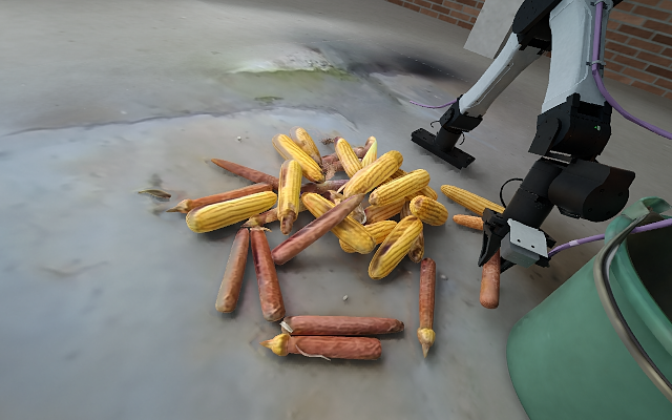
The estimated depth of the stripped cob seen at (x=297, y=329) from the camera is 0.376 meters.
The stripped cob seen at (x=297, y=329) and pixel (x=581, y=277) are 0.384 meters apart.
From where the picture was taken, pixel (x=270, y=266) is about 0.429 meters away.
